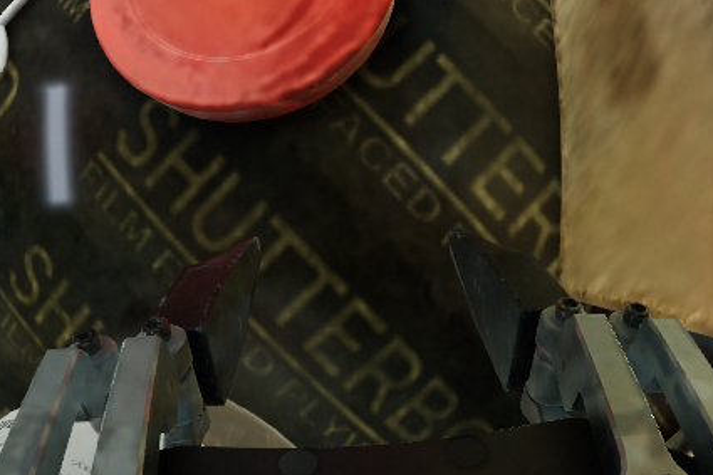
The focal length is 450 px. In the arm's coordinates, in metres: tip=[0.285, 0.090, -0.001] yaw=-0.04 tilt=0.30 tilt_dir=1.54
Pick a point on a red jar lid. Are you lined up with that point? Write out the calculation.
Red jar lid: at (291, 5)
Spot straight below the gripper: (352, 229)
Offset right in the picture ≈ -0.018 m
Offset up in the picture ≈ 0.083 m
Picture right, in the arm's axes = (cos(yaw), sin(yaw)) = (cos(-0.04), sin(-0.04)) = (0.999, -0.040)
Picture up, in the arm's axes = (-sin(yaw), cos(yaw)) = (0.040, 0.999)
Move = offset right * picture right + offset up * picture up = -0.018 * (0.999, -0.040) + 0.083 * (0.040, 0.999) = (-0.015, 0.084) m
New position = tip + move = (0.285, 0.090) + (-0.015, 0.084) = (0.270, 0.174) m
Length of the move = sqrt((-0.015)^2 + 0.084^2) = 0.085 m
Lined up (within 0.02 m)? 0.085 >= 0.02, so no
